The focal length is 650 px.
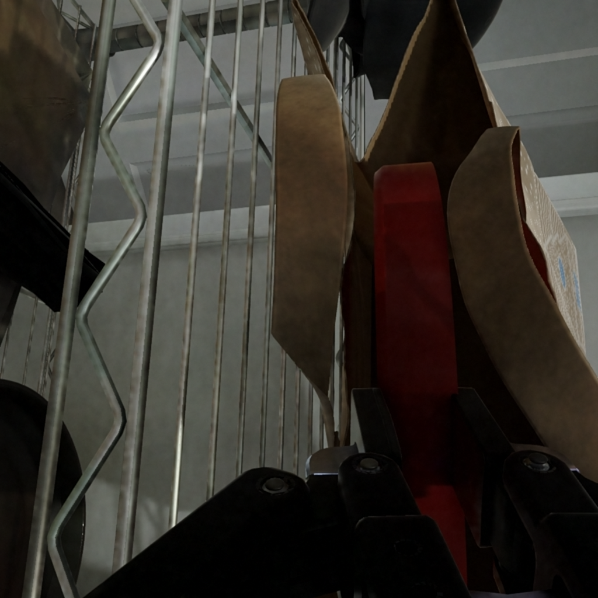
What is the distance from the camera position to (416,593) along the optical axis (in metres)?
0.08

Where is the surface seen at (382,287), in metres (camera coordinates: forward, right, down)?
(0.172, 0.022, -0.003)

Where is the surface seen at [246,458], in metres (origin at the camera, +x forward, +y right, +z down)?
(0.800, -0.065, 0.195)

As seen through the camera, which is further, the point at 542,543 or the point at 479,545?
the point at 479,545

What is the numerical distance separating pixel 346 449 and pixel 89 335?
103mm

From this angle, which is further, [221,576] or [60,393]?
[60,393]

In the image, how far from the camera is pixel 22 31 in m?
0.59

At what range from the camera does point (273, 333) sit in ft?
0.58

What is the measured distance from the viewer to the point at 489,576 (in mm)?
512

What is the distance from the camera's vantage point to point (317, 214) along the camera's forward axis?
171 mm

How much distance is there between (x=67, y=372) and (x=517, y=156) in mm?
151

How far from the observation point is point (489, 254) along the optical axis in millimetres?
156

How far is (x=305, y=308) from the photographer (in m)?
0.18

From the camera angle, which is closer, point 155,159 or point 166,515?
point 155,159

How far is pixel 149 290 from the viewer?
0.668 feet

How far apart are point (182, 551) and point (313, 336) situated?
90mm

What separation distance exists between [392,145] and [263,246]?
25.57 inches
